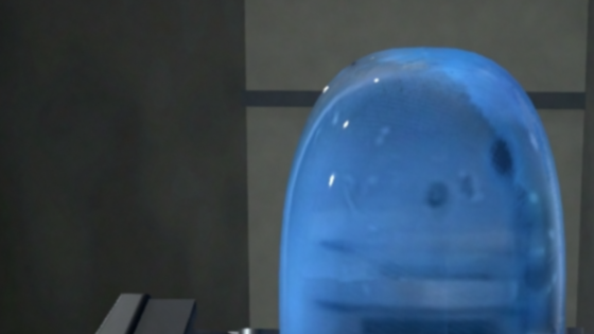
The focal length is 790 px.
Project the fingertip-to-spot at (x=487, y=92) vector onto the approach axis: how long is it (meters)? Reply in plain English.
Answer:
About 0.02 m along the axis.
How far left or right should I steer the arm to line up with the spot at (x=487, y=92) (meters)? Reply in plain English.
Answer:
0.01 m to the right, roughly.
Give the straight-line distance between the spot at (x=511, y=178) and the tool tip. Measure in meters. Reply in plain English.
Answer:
I'd put it at 0.03 m.
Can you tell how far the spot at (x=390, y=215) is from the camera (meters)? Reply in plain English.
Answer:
The camera is 0.15 m from the spot at (x=390, y=215).
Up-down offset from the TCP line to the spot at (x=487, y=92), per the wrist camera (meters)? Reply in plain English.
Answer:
About 0.03 m up.
